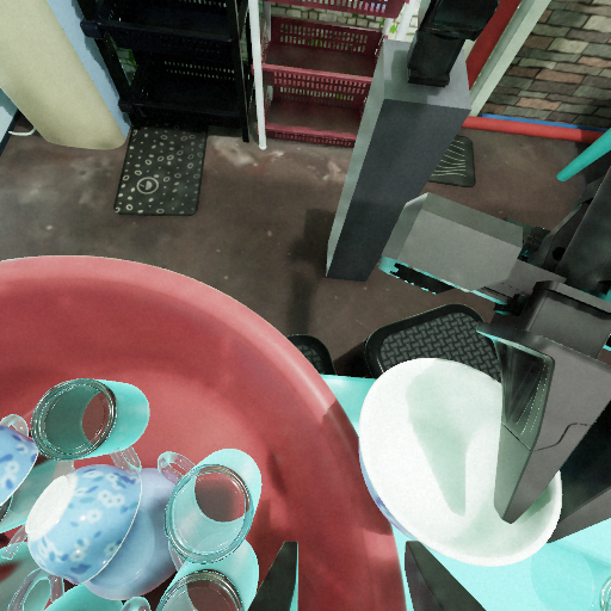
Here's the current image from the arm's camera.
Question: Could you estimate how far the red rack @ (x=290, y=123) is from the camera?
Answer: about 1358 millimeters

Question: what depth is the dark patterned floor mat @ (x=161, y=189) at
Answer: about 1213 millimeters

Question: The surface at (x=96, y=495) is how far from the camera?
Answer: about 245 millimeters

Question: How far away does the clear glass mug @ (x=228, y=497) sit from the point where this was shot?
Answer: about 234 millimeters

